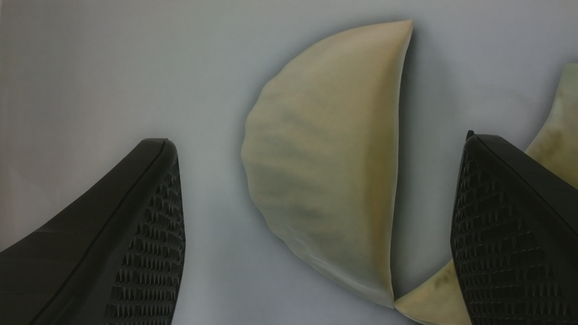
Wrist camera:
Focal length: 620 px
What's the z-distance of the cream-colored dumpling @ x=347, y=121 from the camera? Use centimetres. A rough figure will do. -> Roughly 11 cm.
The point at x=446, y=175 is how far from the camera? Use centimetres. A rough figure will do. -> Roughly 13 cm.
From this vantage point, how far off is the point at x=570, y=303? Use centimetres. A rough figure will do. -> Roughly 7 cm.
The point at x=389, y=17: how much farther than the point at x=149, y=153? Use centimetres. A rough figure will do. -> Roughly 3 cm.
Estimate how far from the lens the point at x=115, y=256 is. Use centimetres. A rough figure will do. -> Roughly 8 cm.
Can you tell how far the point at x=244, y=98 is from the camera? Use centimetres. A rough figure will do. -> Roughly 13 cm.
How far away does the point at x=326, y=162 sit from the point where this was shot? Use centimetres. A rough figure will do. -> Roughly 11 cm.
